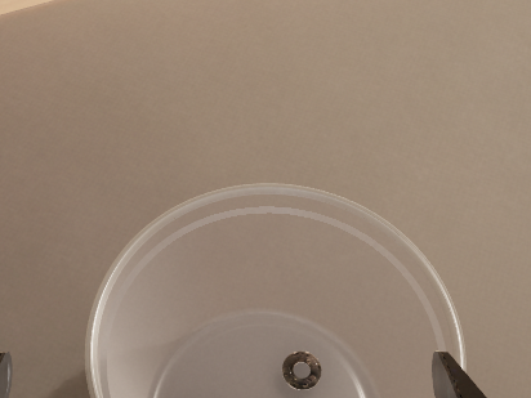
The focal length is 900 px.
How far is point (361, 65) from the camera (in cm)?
44.9
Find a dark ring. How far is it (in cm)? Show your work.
Location: (286, 369)
Endpoints: (287, 356), (315, 384)
Size in pixels = sqrt((315 - 287)^2 + (384 - 356)^2) = 40 px
True size ≈ 1.5 cm
Distance = focal length * true size / size in pixels = 900 * 1.5 / 40 = 33.8 cm
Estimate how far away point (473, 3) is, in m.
0.481
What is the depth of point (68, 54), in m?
0.449
